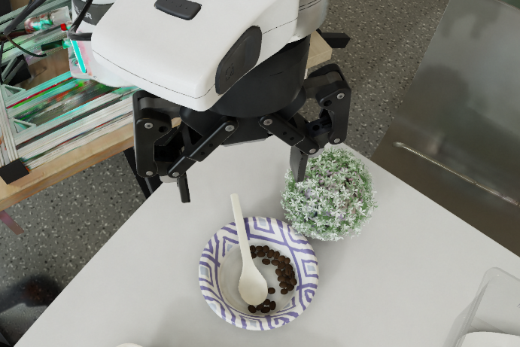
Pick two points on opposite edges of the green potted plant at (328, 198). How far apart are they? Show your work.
True size ≈ 11.7 cm
Endpoints: (292, 220), (371, 174)
Size in pixels = √((371 - 292)² + (220 - 174)²) = 91 px
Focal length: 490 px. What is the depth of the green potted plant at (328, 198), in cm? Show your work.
Distance from the camera = focal length · true size / size in pixels = 490 · 11.7 / 91 = 63.0 cm
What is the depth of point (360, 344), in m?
0.596
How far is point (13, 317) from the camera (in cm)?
119.4
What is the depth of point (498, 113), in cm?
104.8
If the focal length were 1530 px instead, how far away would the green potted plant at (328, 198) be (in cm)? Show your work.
Distance from the camera = focal length · true size / size in pixels = 1530 · 11.7 / 91 = 196.7 cm
